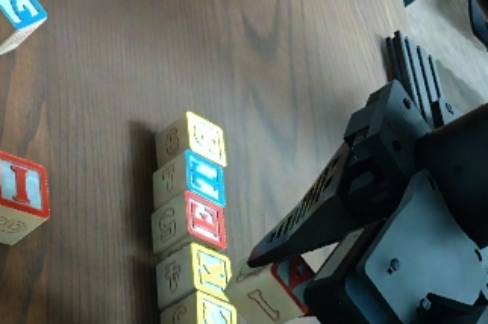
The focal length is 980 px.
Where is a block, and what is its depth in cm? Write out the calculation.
Position in the image: (190, 124)
Endpoints: (154, 141), (222, 139)
Size in pixels = √((222 - 154)² + (141 - 139)²) = 68 px
Actual size ≈ 4.2 cm
Distance from the camera = focal length × actual size / size in pixels = 980 × 4.2 / 68 = 60.5 cm
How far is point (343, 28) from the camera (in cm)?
89.9
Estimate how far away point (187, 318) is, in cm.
52.6
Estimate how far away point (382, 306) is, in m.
0.370
